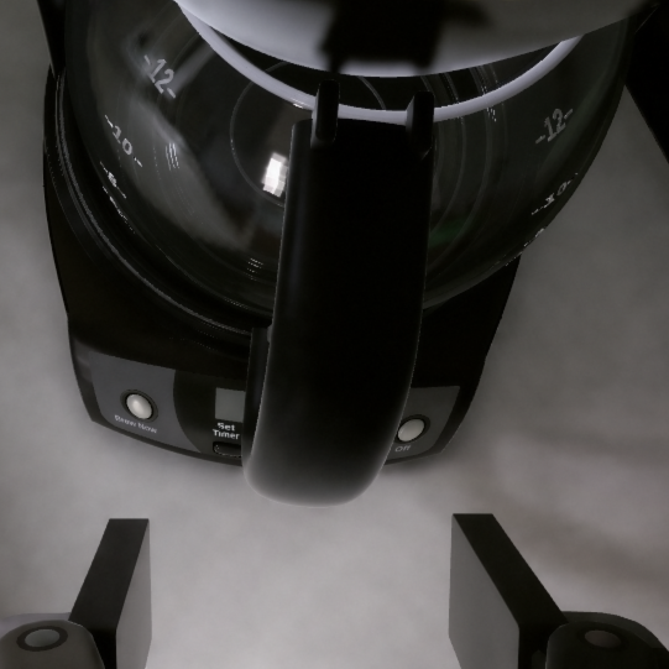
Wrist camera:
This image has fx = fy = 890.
The hand-frame displacement from the fingertips to the point at column 46, row 245 is 9.0 cm to the left, 4.1 cm up and 21.1 cm forward.
